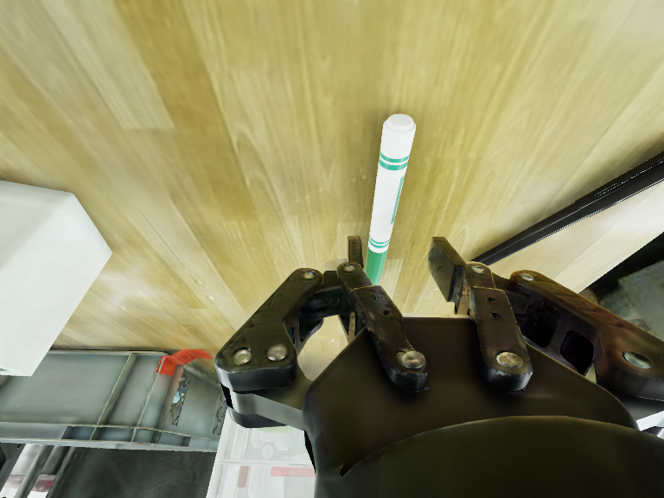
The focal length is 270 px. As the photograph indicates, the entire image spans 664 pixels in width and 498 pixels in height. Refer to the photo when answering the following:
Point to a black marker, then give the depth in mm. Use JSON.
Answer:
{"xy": [517, 242], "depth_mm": 189}

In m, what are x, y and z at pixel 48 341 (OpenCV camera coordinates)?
(-0.181, 0.059, 0.176)

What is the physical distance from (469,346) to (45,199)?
0.24 metres

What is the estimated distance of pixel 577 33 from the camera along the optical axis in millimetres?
105

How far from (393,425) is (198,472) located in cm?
152.6

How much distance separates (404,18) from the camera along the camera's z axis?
0.338ft

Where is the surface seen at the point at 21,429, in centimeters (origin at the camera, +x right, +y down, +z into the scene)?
(-40.1, 23.3, 35.4)

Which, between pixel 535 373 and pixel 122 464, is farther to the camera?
pixel 122 464

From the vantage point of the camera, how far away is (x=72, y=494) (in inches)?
45.99

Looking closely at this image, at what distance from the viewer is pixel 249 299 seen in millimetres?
287

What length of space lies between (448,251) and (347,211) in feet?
0.23

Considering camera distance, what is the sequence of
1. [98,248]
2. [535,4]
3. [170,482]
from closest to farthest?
[535,4]
[98,248]
[170,482]

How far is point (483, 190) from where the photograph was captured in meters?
0.17

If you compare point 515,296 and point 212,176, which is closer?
point 515,296

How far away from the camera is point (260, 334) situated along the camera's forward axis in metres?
0.09

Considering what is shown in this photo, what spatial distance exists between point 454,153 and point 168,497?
159.8 cm

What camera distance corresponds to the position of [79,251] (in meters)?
0.19

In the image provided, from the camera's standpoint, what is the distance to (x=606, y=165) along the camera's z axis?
150 mm
